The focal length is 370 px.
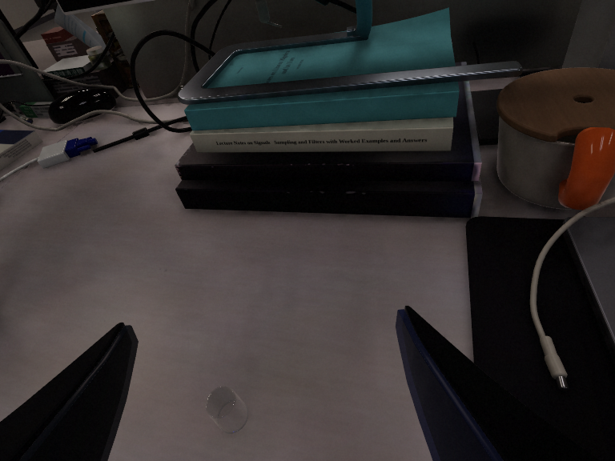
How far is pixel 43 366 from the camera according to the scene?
29.1 cm

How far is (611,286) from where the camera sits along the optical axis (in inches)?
9.58

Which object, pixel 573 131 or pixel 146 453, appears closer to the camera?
pixel 146 453

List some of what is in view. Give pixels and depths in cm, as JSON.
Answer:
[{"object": "black book", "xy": [467, 152], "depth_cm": 31.8}, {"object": "round container", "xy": [557, 171], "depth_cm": 28.9}, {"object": "clear cylinder", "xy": [231, 409], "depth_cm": 21.6}]

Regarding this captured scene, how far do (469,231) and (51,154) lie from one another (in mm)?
575

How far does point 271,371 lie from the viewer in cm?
25.6

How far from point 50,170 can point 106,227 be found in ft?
0.711

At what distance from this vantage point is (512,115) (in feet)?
0.970

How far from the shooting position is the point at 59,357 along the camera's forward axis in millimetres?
294

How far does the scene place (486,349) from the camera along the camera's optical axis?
24.0 centimetres

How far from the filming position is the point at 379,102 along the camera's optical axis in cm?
31.9

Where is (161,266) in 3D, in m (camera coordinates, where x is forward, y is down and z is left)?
(0.351, 0.034, 0.140)

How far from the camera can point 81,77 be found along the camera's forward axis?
0.679m

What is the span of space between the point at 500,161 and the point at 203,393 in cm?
31.3

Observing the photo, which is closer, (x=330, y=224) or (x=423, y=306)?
(x=423, y=306)

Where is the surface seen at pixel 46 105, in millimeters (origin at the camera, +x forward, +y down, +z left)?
(661, -227, 474)

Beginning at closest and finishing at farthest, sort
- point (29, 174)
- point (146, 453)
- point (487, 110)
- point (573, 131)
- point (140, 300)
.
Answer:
point (146, 453) → point (573, 131) → point (140, 300) → point (487, 110) → point (29, 174)

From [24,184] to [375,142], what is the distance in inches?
19.71
